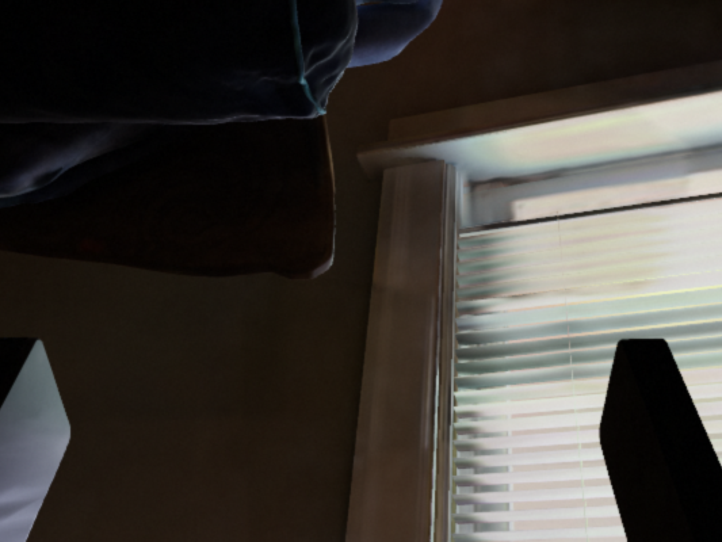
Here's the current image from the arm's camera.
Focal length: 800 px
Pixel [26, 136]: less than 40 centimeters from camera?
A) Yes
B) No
B)
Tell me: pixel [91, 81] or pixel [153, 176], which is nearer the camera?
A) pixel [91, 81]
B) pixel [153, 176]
A)
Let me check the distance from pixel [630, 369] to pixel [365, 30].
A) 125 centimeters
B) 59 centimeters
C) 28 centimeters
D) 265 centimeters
B)
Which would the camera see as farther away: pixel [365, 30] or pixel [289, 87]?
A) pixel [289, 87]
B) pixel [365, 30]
B)
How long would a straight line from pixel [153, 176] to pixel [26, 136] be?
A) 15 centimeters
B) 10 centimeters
B)
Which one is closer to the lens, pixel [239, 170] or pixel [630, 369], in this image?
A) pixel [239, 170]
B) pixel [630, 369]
B)
